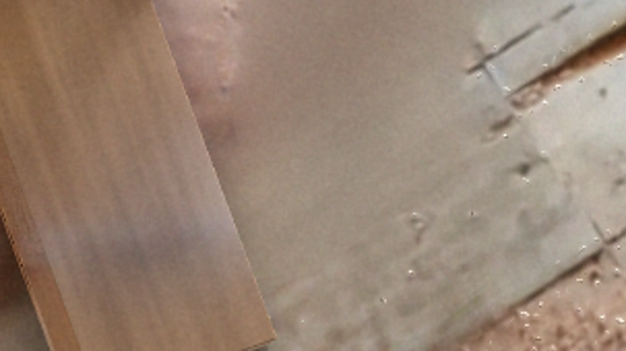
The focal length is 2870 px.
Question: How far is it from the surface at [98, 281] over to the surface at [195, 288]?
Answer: 3.7 centimeters

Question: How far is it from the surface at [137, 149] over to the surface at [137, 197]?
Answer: 1.8 centimeters

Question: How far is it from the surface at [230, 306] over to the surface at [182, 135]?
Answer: 6.7 centimeters

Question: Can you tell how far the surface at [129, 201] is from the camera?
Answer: 107.7 centimeters

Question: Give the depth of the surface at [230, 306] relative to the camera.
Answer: 107.6 centimeters

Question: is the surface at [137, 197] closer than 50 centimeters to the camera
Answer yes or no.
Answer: No

